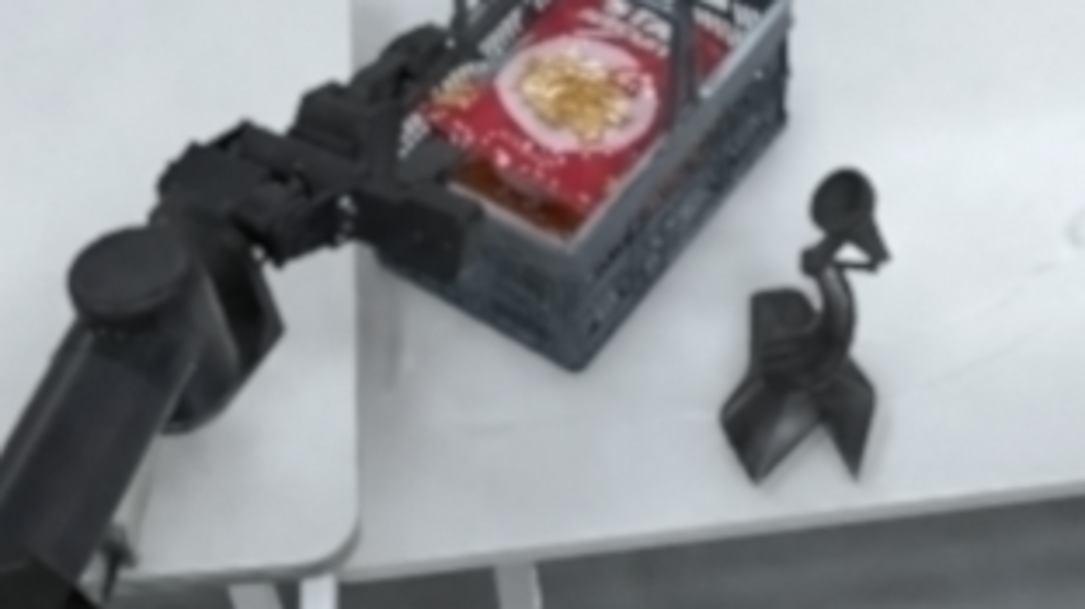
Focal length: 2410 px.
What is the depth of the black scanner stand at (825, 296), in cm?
176.7
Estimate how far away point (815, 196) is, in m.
1.719
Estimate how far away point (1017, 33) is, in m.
1.982
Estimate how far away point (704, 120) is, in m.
1.775
